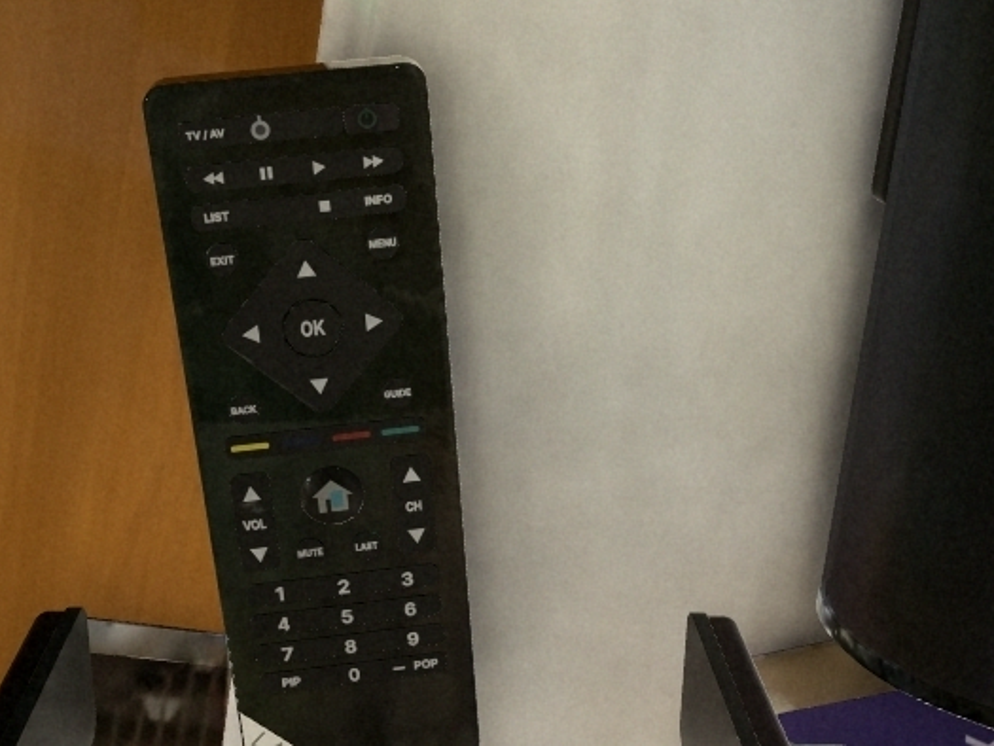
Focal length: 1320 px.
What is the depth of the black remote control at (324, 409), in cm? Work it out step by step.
Real size ≈ 5.5 cm
Opposite edges: (191, 422), (454, 398)
Size in the image = √((454 − 191)² + (422 − 398)²) = 264 px
Depth = focal length × real size ÷ size in the image = 1320 × 5.5 ÷ 264 = 27.5 cm
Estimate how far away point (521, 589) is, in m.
0.325
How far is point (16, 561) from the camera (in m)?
1.011
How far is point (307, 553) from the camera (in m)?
0.286
